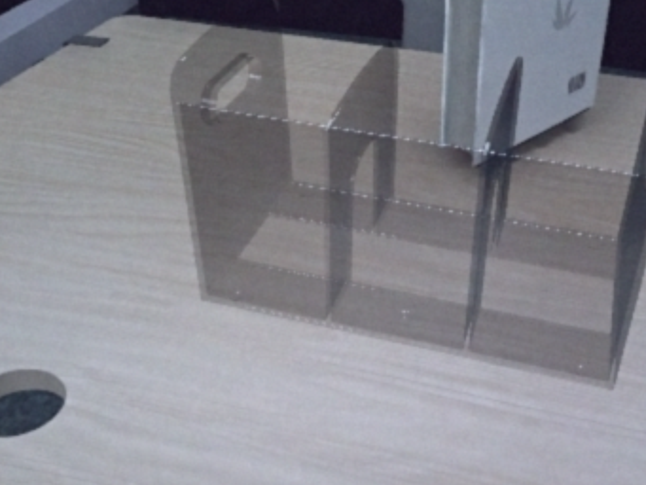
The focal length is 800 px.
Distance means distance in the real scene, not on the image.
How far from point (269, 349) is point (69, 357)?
0.353ft

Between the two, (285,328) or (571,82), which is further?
(571,82)

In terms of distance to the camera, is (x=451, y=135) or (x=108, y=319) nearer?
(x=108, y=319)

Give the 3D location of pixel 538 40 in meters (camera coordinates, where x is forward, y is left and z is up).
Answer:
(0.553, -0.154, 0.143)

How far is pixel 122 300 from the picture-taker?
1.579 ft

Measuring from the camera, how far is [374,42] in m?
2.49

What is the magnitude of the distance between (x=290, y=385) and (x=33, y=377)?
0.456ft

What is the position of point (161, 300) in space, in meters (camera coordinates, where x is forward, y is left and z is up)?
(0.480, 0.095, -0.034)

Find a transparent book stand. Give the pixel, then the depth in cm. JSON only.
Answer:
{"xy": [355, 268], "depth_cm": 42.4}

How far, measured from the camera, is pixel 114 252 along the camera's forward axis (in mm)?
520

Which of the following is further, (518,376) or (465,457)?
(518,376)

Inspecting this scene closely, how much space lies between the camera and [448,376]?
42.5cm

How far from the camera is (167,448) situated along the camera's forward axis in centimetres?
39.2

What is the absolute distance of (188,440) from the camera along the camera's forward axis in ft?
1.30

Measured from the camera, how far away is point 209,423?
1.323ft

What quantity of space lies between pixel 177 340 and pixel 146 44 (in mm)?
447

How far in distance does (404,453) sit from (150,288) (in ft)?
0.63

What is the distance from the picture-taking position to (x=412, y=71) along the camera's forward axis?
0.75 m
